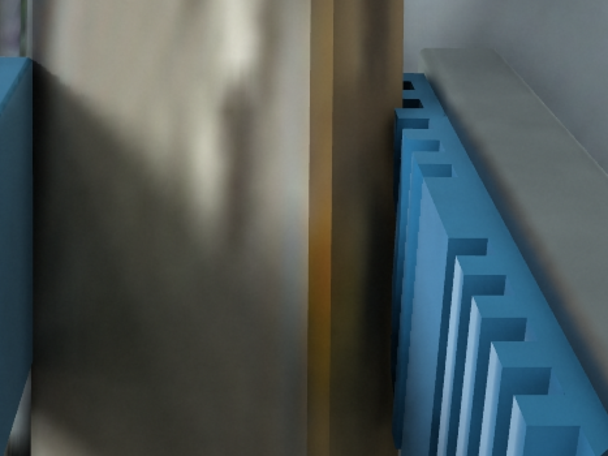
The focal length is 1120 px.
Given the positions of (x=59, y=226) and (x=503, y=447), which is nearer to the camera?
(x=503, y=447)

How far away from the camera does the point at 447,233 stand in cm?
5.7

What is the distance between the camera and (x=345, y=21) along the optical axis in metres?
0.069

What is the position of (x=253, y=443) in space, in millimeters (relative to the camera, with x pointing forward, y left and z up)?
(72, 3, -14)

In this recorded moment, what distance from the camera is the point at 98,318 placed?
7.8 centimetres

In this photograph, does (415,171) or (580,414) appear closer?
(580,414)

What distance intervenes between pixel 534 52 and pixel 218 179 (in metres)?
0.047

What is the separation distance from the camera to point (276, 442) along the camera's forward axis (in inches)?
2.79

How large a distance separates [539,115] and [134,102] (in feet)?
0.088

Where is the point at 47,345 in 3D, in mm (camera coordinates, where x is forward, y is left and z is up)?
(81, 19, -9)

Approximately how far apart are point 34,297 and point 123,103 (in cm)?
1.7

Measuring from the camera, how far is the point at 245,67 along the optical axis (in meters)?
0.070

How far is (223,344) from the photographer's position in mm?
73

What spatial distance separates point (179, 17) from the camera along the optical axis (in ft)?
0.238

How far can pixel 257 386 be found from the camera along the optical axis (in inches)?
2.81

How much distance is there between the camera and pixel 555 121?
0.225ft

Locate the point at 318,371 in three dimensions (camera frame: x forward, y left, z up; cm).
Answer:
(6.9, -0.1, -0.9)
